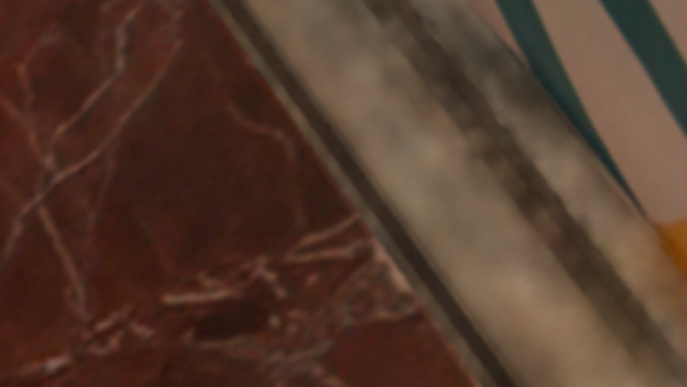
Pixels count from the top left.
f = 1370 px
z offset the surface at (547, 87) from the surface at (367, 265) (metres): 0.065
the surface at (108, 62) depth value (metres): 0.230
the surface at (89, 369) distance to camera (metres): 0.213
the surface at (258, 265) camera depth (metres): 0.221
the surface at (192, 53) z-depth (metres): 0.232
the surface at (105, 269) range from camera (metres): 0.219
